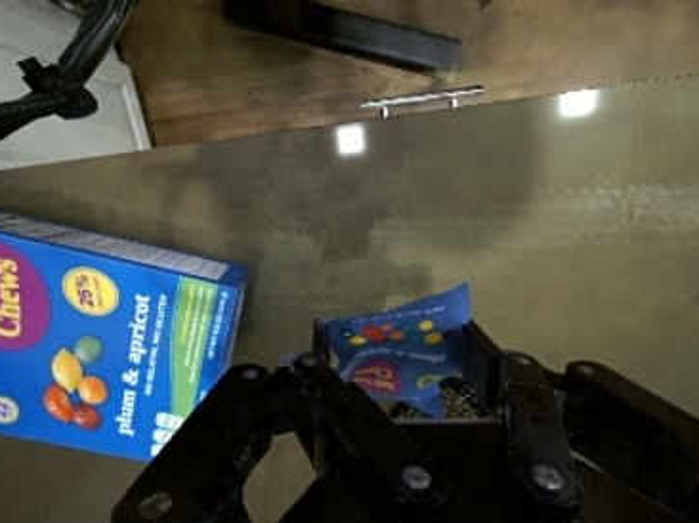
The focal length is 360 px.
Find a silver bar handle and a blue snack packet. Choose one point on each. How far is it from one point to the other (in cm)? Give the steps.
Silver bar handle: pixel (396, 102), depth ~ 38.5 cm
Blue snack packet: pixel (394, 367), depth ~ 16.6 cm
Offset in the image plane ~ 22.9 cm
Depth offset = 38.5 - 16.6 = 21.9 cm
Distance = sqrt(offset in the image plane**2 + depth offset**2) = sqrt(22.9**2 + 21.9**2) = 31.7 cm
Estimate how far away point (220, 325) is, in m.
0.266
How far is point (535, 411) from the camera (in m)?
0.089
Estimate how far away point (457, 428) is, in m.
0.092
